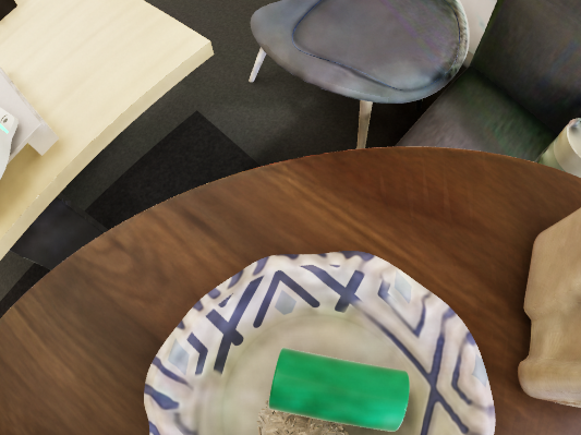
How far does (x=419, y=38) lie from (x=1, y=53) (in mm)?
1081

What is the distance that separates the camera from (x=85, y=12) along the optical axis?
648mm

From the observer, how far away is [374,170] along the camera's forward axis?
0.750ft

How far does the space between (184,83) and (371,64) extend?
0.86 metres

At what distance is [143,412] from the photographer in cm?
18.5

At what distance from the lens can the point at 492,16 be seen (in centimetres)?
95.6

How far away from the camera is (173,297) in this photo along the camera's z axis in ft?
0.68

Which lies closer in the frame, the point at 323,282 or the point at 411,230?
the point at 323,282

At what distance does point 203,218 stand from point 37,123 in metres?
0.44

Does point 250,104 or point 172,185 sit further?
point 250,104

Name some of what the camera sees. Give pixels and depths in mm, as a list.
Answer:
- chair (403, 53): 1081 mm
- green cylinder (361, 407): 156 mm

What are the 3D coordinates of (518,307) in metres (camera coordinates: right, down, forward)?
(0.126, 0.048, 0.198)

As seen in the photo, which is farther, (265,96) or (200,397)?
(265,96)

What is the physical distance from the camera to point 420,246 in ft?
0.70

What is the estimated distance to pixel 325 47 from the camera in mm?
1073

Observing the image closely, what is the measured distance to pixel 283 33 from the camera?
1.09m

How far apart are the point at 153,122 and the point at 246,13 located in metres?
0.69

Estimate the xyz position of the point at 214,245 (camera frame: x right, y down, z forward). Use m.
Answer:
(-0.041, 0.015, 0.215)
